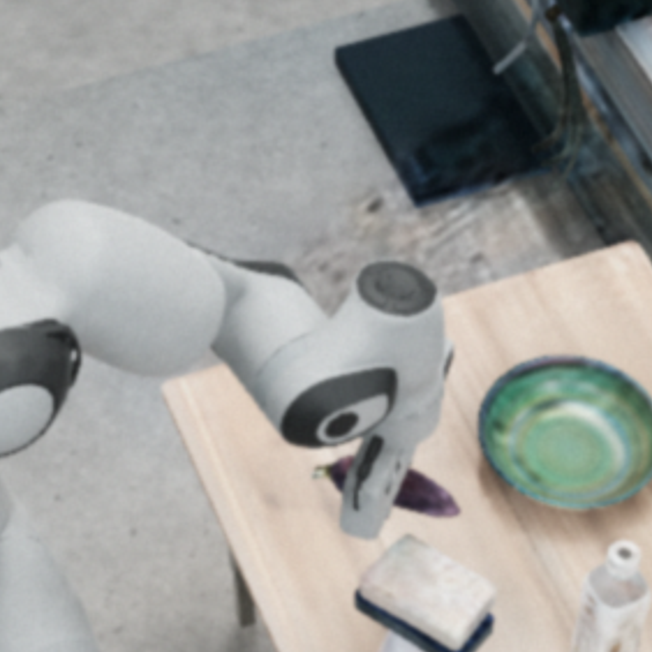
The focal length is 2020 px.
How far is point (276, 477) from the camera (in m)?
2.218
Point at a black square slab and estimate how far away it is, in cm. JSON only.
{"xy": [412, 112], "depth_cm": 311.2}
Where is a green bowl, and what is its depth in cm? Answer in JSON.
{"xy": [599, 458], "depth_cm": 223.3}
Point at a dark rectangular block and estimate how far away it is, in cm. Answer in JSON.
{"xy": [398, 627], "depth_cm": 196.3}
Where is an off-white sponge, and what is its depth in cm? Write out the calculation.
Pixel: (394, 581)
Edges: (376, 559), (480, 622)
Apparent span = sqrt((480 - 376)^2 + (622 - 559)^2) = 122 px
Physical span: about 11.8 cm
Distance from the camera = focal length * physical span / apparent span = 2020 * 11.8 / 122 = 195.4 cm
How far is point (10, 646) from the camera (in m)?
1.633
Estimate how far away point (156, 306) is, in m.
1.486
